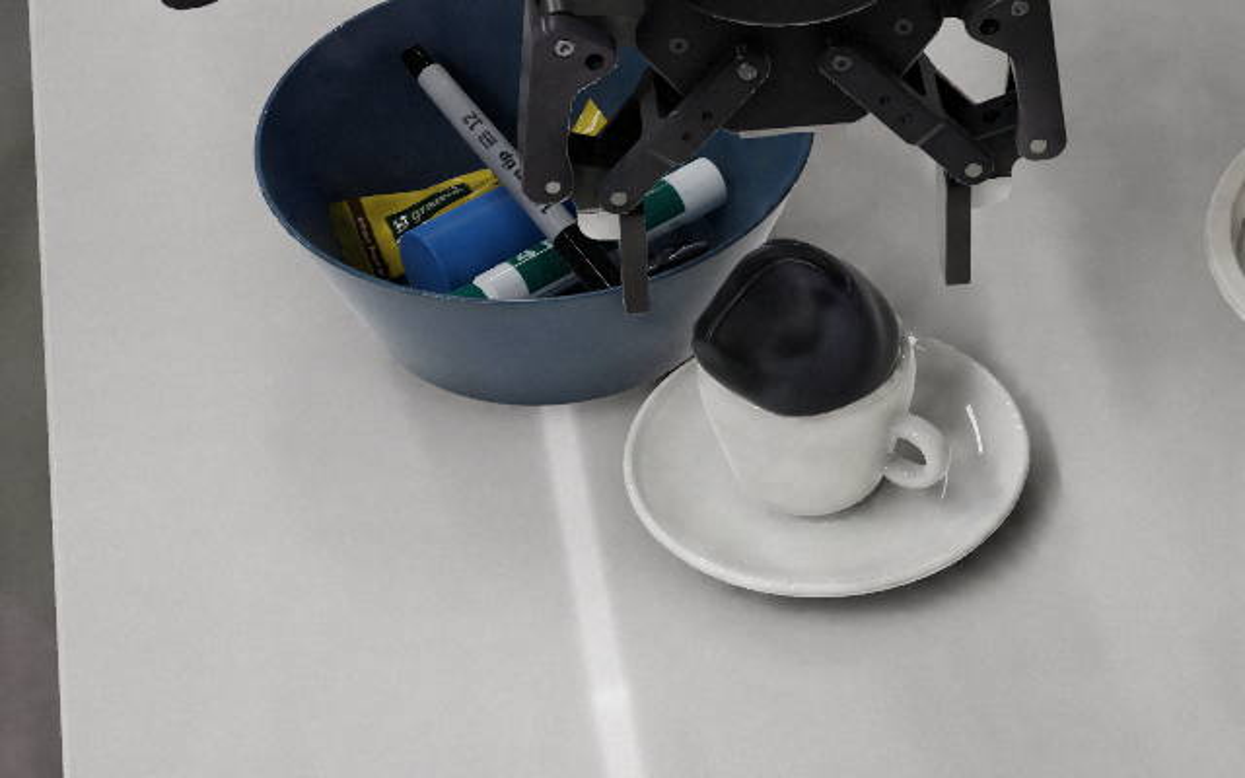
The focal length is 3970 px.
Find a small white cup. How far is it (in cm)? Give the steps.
Pixel: (782, 452)
Edges: (724, 448), (909, 402)
Size in pixels = √((909 − 724)² + (448 − 402)²) = 191 px
Physical size ≈ 5.6 cm
Distance = focal length × physical size / size in pixels = 3970 × 5.6 / 191 = 116.4 cm
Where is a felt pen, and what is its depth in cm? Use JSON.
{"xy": [557, 218], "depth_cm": 125.7}
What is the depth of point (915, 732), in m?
1.127
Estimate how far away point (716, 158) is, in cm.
130.1
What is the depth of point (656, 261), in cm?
127.8
